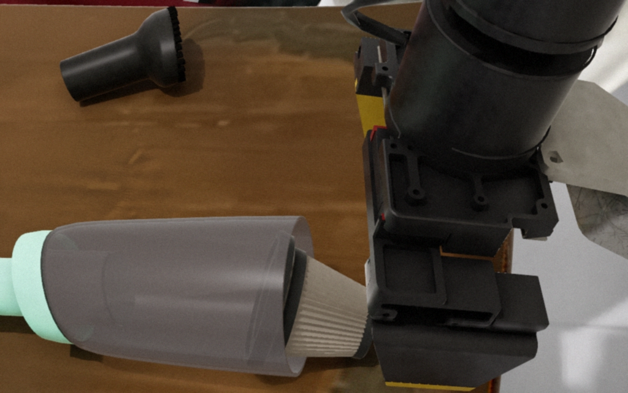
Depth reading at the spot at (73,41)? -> 63.4 cm
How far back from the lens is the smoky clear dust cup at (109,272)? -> 37.7 cm
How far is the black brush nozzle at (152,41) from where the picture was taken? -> 54.9 cm
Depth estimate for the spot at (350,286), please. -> 39.6 cm
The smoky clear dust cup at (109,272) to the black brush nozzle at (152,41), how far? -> 22.7 cm
